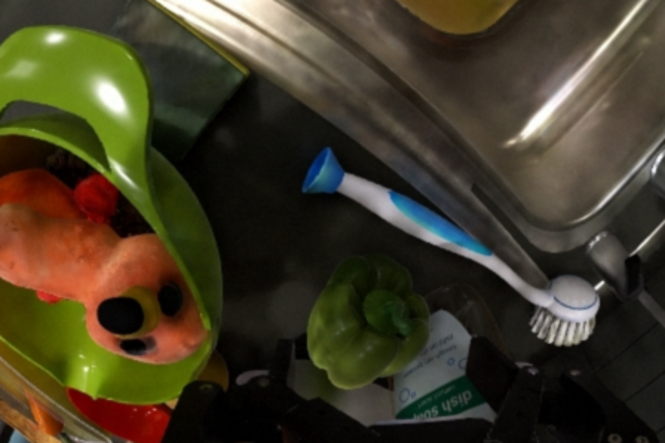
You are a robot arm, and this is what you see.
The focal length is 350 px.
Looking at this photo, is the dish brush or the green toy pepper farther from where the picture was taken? the dish brush
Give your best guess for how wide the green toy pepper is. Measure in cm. 7.5 cm
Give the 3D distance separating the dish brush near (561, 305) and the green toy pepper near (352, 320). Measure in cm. 17.0 cm
